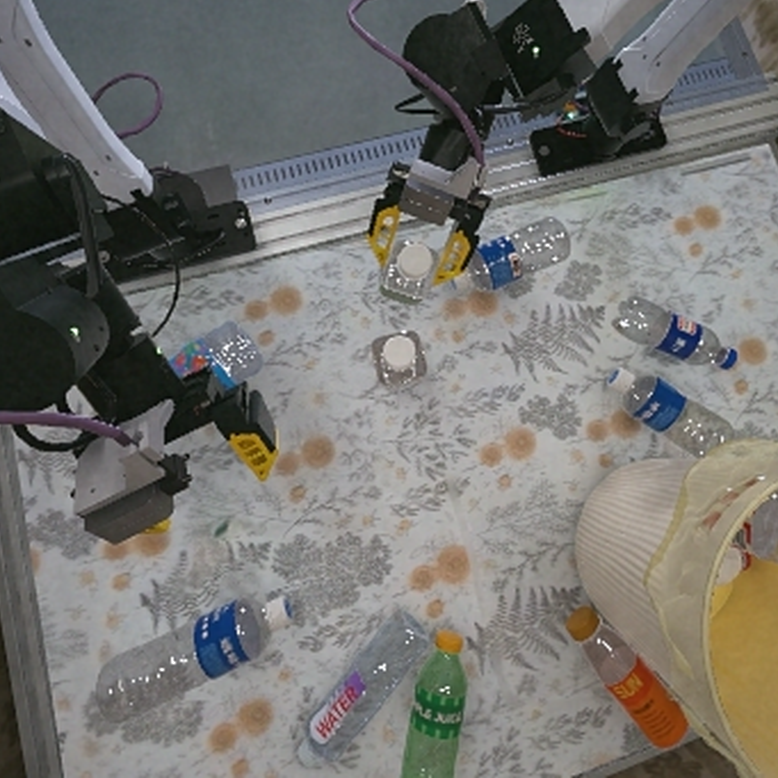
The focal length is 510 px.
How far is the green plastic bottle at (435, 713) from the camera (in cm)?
55.9
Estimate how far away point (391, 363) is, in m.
0.53
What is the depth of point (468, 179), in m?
0.41
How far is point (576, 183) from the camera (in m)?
0.75
